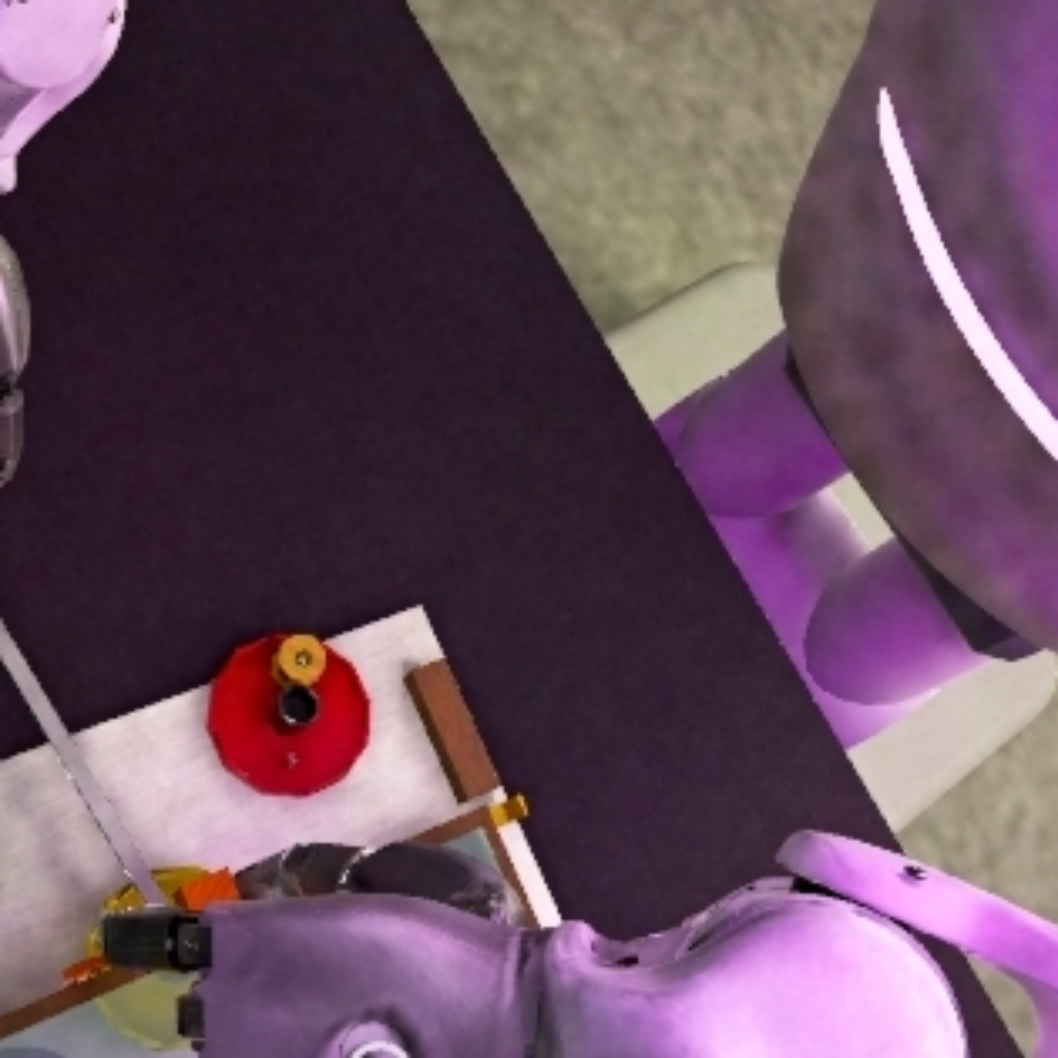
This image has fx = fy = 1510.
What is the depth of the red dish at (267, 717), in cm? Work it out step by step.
True size ≈ 7.5 cm
Edge pixels: (252, 643), (324, 788)
Size in pixels = √((324 − 252)² + (788 − 643)²) = 162 px
Depth = focal length × true size / size in pixels = 1510 × 7.5 / 162 = 69.9 cm
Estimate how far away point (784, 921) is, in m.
0.378
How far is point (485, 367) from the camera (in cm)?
78.9
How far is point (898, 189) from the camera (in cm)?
53.9
